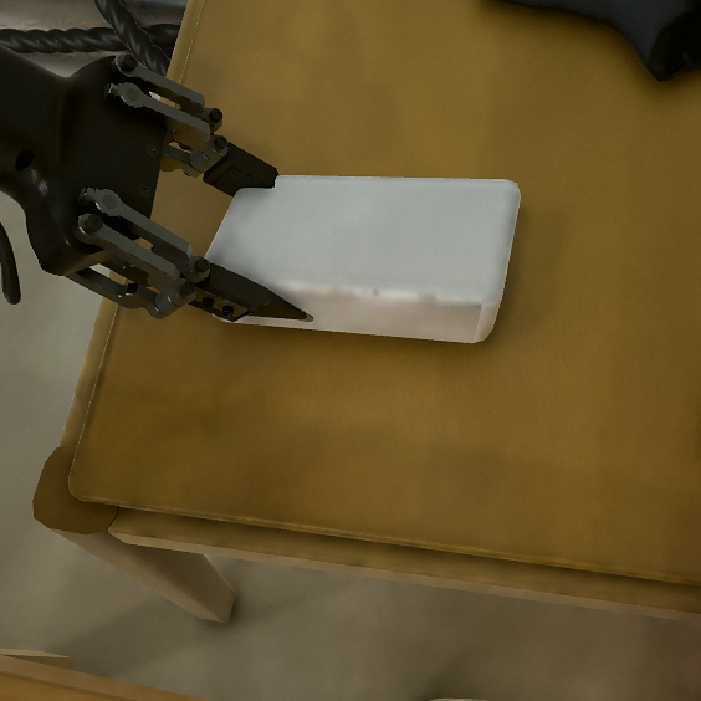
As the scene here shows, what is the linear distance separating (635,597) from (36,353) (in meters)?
0.694

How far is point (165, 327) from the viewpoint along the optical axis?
0.424 meters

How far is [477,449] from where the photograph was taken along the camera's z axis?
1.304ft

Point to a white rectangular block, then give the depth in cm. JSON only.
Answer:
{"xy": [414, 271], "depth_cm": 36.9}

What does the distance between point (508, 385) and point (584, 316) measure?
0.055 m

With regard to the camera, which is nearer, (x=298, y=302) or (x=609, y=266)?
(x=298, y=302)

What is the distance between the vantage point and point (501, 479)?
0.392 metres

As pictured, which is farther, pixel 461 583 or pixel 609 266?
pixel 609 266

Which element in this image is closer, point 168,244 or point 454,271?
point 168,244

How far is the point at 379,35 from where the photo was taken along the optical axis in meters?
0.492

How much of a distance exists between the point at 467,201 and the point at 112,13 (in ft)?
2.368

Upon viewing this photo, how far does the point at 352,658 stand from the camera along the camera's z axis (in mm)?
770

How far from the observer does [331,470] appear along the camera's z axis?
0.395 meters

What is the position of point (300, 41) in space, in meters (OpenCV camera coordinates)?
(-0.029, -0.178, 0.491)

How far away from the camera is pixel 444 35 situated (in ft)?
1.611

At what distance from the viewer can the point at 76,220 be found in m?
0.307

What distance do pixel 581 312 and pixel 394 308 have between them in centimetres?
10.7

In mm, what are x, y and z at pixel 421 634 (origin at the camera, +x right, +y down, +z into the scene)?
(66, 262, 777)
